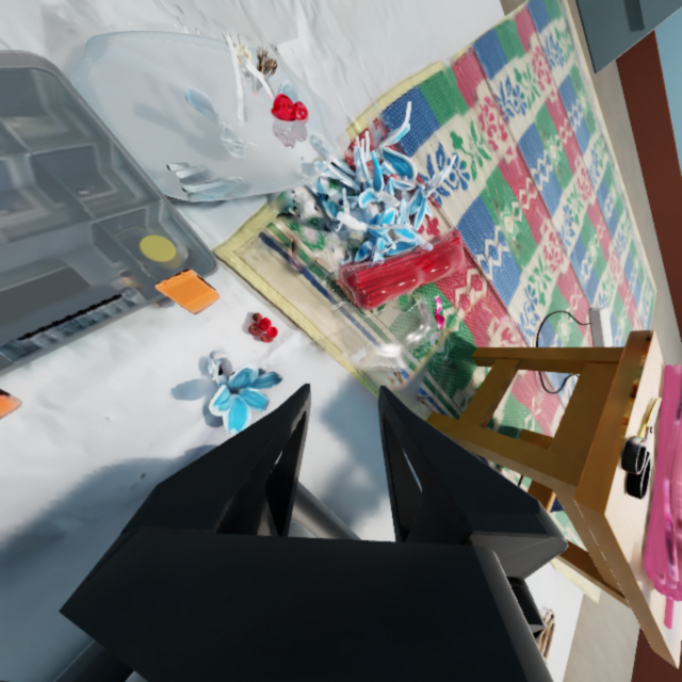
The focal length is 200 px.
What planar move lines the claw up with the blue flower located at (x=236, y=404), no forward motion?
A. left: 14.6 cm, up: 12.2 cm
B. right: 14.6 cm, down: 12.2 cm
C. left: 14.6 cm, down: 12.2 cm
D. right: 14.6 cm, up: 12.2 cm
C.
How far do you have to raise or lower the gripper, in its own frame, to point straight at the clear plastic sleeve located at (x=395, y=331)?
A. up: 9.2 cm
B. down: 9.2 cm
B.
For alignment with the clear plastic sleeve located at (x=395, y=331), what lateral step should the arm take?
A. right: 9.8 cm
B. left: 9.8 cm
A.
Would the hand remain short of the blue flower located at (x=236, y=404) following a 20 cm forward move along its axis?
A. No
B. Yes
A.
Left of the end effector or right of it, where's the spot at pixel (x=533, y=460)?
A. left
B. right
B.
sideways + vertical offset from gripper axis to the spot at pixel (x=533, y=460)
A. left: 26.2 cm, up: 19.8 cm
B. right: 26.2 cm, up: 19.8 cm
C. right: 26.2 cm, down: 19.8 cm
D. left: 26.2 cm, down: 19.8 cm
C.
